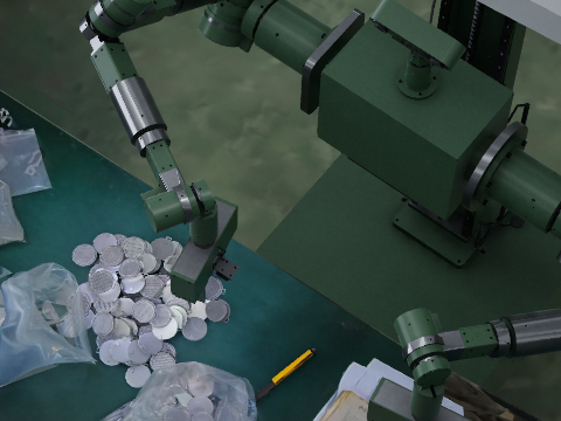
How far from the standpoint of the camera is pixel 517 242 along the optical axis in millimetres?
4091

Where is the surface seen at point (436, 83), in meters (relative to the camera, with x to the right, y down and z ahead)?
(0.252, -0.205, 3.375)

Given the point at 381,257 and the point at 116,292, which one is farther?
the point at 381,257

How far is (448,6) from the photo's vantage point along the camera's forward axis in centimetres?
348.1

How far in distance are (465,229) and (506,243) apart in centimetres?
11.9

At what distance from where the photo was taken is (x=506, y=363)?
4.037 m

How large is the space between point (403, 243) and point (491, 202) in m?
0.195

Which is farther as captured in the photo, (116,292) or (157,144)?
(116,292)

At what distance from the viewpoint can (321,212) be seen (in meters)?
4.115

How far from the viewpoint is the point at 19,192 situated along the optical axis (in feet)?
11.608

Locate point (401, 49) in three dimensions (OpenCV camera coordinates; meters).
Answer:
(0.198, -0.262, 3.414)

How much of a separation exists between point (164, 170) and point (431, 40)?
459 millimetres

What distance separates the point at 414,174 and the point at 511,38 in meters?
0.277

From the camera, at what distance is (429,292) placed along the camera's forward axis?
13.230ft

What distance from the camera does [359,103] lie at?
338.5 cm

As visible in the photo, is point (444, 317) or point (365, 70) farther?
point (444, 317)

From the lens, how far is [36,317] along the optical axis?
3.376 meters
